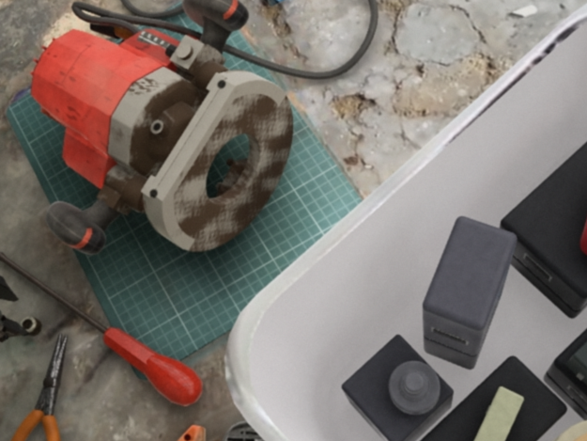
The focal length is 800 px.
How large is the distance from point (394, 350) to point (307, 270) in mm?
46

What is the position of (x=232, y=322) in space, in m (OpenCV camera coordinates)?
(-0.059, 0.099, 0.779)

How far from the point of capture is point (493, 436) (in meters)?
0.239

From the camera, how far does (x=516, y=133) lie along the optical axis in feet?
0.909

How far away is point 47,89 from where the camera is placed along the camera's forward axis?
806 mm

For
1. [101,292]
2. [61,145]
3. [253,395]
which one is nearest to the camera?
[253,395]

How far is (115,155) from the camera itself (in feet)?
2.492

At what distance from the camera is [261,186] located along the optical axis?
796 millimetres

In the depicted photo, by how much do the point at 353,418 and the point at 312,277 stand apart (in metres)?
0.070

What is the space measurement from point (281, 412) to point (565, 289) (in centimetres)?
10.4

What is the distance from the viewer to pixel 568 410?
275 millimetres

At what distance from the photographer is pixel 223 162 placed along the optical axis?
84.7 centimetres

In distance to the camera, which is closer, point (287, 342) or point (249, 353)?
point (249, 353)

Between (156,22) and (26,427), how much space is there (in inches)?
16.73

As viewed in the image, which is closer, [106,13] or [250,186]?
[250,186]

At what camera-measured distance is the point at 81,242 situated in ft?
2.422

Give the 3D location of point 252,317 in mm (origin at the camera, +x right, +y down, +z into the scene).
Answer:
(-12, 28, 235)
